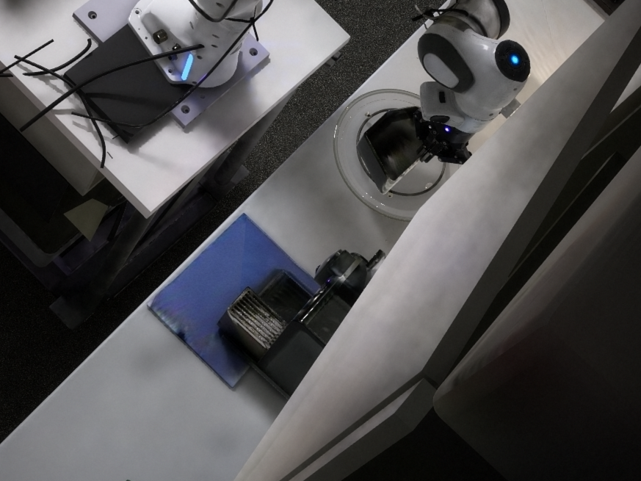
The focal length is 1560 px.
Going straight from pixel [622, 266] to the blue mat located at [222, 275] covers 5 feet.
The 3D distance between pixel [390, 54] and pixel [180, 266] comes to 5 feet.
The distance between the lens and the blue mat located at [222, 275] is 9 feet.
